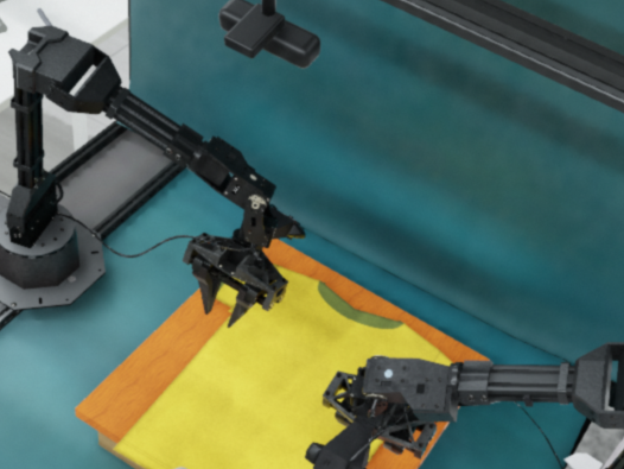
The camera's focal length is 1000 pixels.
**How far apart are the spot at pixel (256, 190) and the board @ (146, 366) in real space, point to point, in metres?**
0.32

**How far apart are the spot at pixel (350, 464) and the spot at pixel (57, 328) in real space, point to point, in metres?**
0.62

**How far apart are the spot at pixel (556, 20) and the spot at pixel (286, 447) in real space, point to point, in metres?**
0.69

**How far apart are the spot at pixel (581, 143) and the spot at pixel (508, 175) in real space, point to point, in metres?**
0.15

